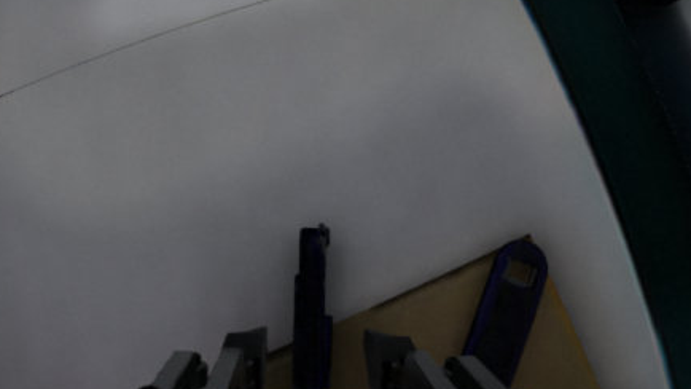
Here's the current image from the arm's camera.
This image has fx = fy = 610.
the dark cover plate at (503,305) vert. offset from the gripper axis, wrist cam (meters; positive means down) ... -0.005
wrist frame vert delta from the gripper's centerline to point (395,298) (meters; count down as positive) ... -0.008
EE-frame delta to point (433,113) (meters; use signs: + is right and down and forward) ... [+0.059, -0.091, +0.056]
lateral move to align with the dark cover plate at (503,305) (meters; use signs: + is right) ... +0.086
left or right from the fingertips to point (395,298) ... right
the dark cover plate at (503,305) depth (from camera) (meters) ... 0.261
